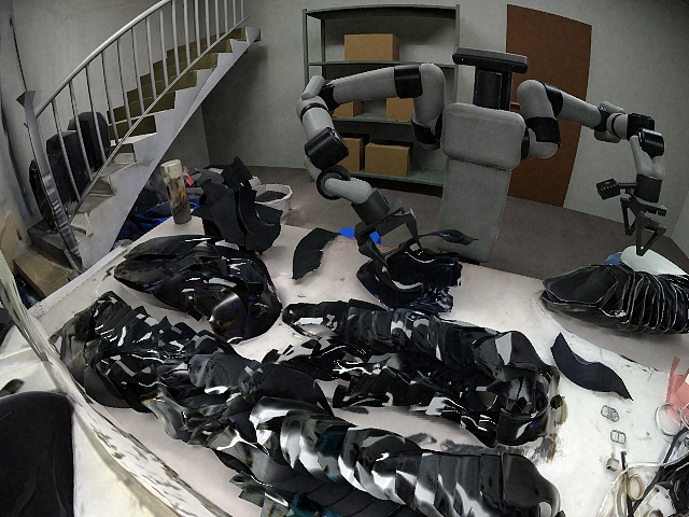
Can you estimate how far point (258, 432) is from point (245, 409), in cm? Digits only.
6
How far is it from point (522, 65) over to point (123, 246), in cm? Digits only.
123
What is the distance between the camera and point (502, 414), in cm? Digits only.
35
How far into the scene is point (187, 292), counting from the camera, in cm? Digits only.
57
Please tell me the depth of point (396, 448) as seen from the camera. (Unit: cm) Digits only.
30
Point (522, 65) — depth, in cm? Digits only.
50
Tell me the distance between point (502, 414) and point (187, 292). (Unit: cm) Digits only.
60
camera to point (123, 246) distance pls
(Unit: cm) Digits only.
83
